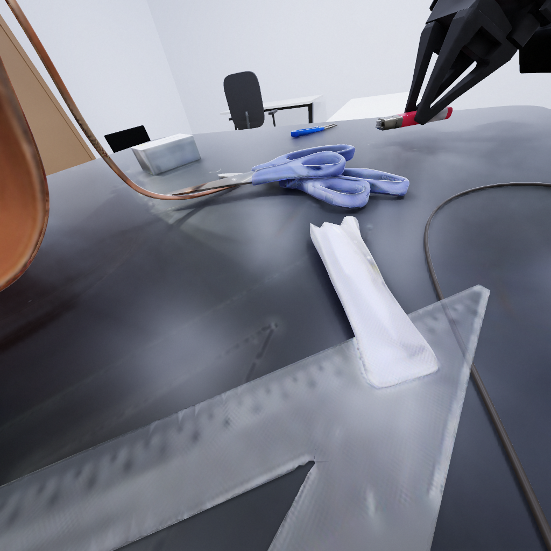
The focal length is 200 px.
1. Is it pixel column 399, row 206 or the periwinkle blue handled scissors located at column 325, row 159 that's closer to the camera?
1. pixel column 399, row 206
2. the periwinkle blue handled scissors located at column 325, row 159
1.
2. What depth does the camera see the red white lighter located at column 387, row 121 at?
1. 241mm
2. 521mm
1.
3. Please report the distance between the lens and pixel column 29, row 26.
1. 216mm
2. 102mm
2.
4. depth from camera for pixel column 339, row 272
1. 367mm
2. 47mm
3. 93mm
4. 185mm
3.
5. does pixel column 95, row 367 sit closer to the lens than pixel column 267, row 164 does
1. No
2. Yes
2.
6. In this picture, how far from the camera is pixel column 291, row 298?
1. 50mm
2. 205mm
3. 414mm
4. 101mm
4.
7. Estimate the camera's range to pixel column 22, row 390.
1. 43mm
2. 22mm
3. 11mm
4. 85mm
4.
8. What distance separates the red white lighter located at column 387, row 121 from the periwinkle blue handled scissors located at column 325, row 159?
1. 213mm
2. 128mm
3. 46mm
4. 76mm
2.
